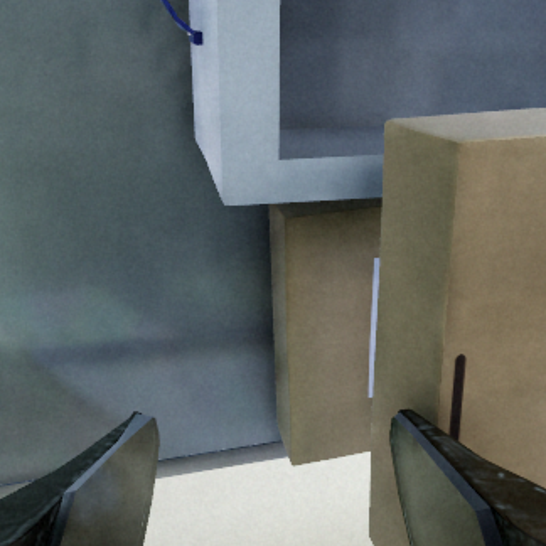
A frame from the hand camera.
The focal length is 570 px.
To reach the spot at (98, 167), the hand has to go left.
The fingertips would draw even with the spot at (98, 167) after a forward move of 5 inches.
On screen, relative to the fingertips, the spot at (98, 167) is higher.
